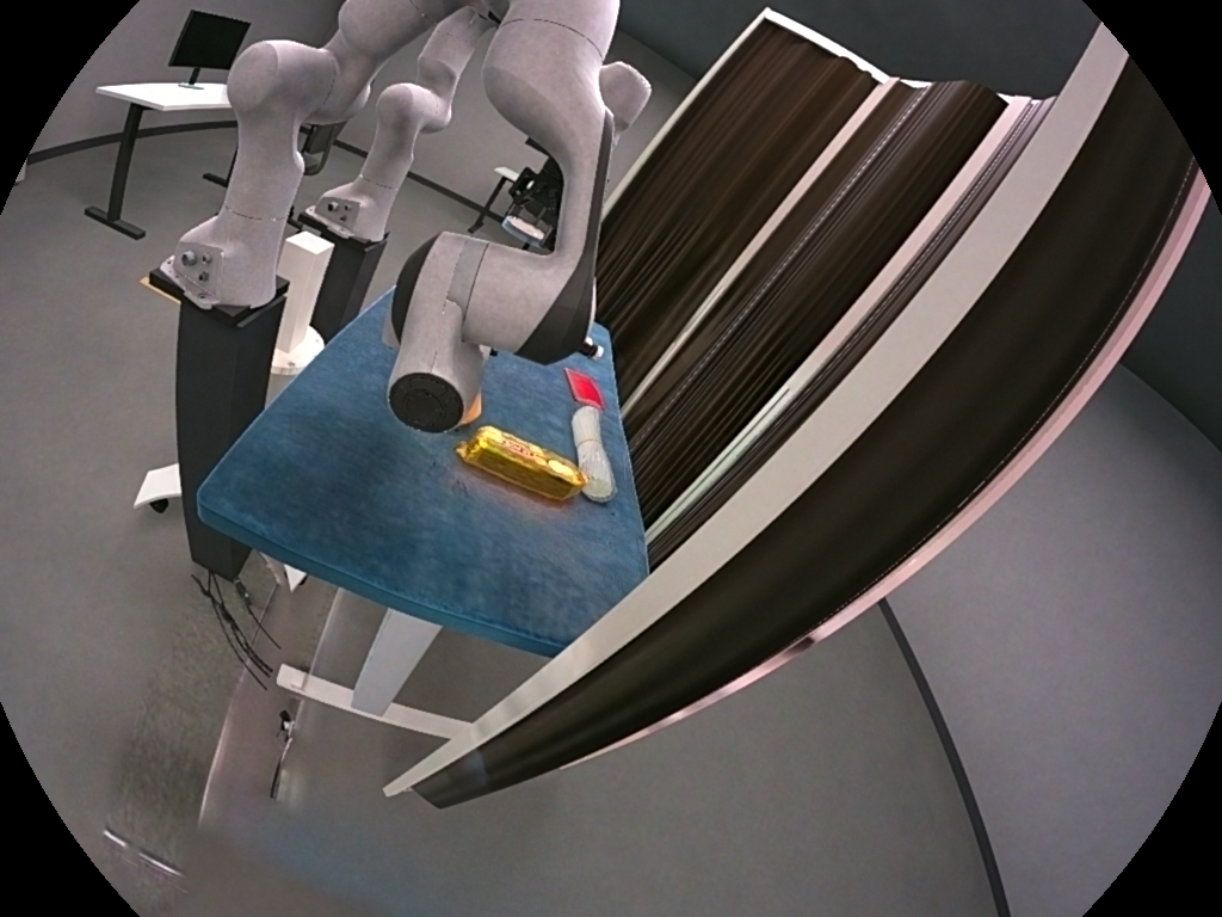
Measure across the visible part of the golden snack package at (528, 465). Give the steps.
True size ≈ 17.9 cm
Opposite edges: (470, 441), (582, 488)
Size in pixels = sqrt((582 - 470)^2 + (488 - 441)^2) = 121 px
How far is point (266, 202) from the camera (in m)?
0.423
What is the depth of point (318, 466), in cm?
44.3
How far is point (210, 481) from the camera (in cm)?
33.4
